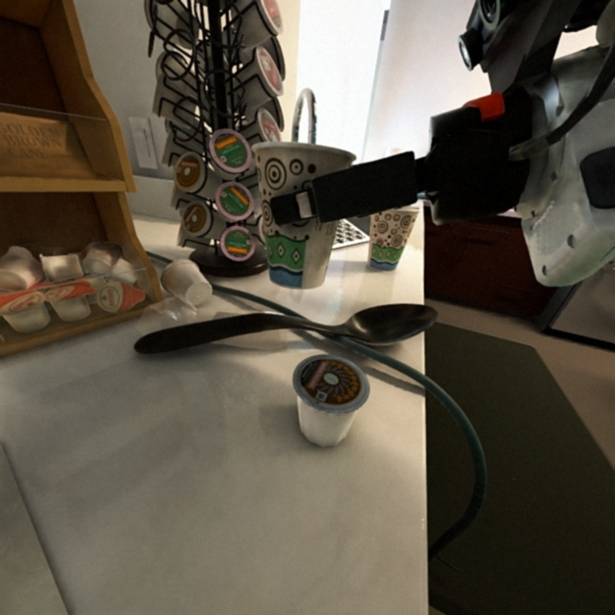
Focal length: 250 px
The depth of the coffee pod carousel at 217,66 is 12.3 inches.
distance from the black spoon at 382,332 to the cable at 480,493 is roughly 6.5 inches
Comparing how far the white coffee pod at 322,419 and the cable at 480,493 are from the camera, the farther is the cable.
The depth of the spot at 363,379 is 6.4 inches.
